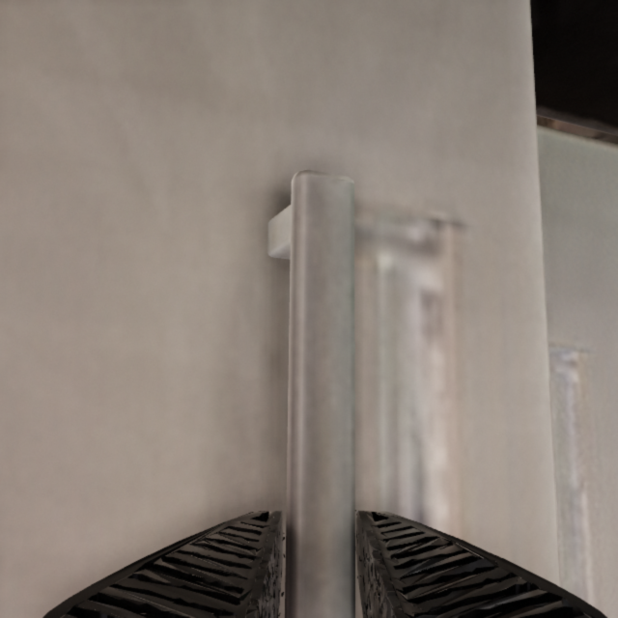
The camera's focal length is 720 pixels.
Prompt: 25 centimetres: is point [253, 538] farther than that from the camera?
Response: no

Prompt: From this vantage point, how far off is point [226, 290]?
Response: roughly 14.3 centimetres

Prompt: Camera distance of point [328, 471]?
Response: roughly 12.2 centimetres

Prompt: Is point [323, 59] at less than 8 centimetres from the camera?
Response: no

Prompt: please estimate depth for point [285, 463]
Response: roughly 14.2 centimetres

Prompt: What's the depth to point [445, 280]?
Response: roughly 16.5 centimetres

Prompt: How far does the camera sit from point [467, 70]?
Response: roughly 17.9 centimetres

